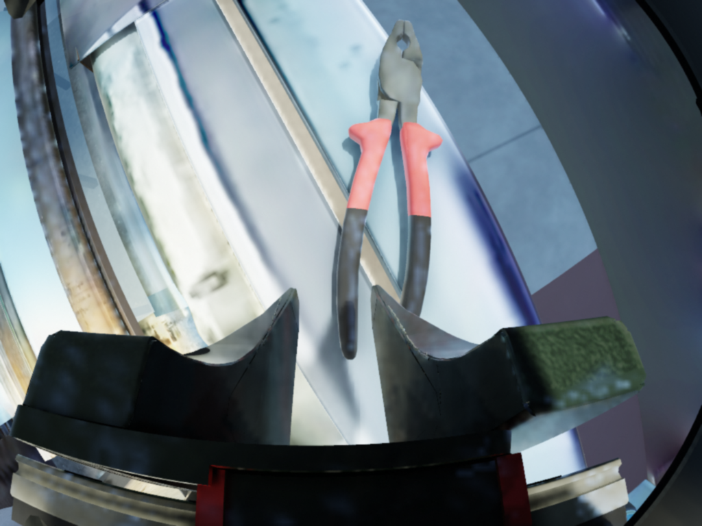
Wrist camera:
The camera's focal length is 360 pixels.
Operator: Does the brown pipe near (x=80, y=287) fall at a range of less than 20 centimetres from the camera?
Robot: No
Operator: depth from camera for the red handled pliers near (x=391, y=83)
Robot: About 18.2 centimetres
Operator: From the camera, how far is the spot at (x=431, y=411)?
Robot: About 6.4 centimetres
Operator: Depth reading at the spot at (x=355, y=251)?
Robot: About 18.4 centimetres
